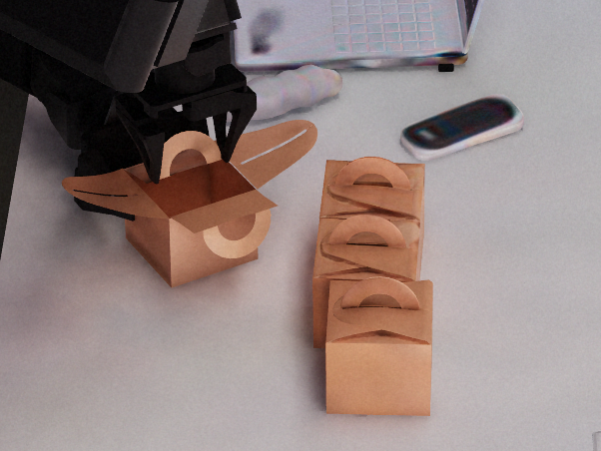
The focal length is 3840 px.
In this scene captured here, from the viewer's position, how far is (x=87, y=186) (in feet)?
11.966

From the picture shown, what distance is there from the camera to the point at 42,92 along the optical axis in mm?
3869

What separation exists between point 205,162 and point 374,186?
0.167 metres

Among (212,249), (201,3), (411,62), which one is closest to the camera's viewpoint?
(201,3)

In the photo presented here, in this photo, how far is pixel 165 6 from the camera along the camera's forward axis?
10.674ft

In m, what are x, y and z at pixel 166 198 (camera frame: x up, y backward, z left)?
(0.027, -3.751, 0.131)

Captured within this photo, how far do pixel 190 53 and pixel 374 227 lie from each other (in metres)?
0.237

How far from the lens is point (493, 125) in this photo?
3.888 m

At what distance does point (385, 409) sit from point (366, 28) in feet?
2.104

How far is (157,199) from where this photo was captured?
12.289 ft

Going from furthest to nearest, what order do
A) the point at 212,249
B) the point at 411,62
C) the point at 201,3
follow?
the point at 411,62 > the point at 212,249 > the point at 201,3

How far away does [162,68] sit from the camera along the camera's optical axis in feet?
11.809

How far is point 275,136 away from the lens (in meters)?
3.738

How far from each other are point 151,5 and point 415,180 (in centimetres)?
51.9

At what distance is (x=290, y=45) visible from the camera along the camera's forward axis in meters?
4.009

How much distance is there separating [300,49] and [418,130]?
191 millimetres

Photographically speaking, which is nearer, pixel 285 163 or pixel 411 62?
pixel 285 163

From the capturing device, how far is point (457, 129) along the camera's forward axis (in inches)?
152.86

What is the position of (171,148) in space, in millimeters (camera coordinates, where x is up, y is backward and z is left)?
(74, -3670, 123)

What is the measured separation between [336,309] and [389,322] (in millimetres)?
54

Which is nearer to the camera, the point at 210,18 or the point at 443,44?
the point at 210,18

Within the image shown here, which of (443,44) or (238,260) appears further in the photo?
(443,44)

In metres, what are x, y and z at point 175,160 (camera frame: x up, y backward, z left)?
(0.063, -3.710, 0.121)
